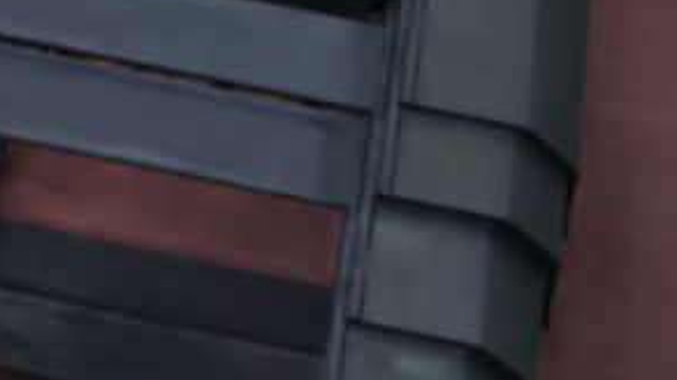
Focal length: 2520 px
Work out how far point (274,344) is from the camera's viewpoint. Answer in m. Return JSON.

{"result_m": 1.20}

Point (151,267) to point (24,205), how far? Answer in m. Return JSON.

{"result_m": 0.07}

need distance point (274,344) to point (300,256)
Answer in m. Return JSON.

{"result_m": 0.05}

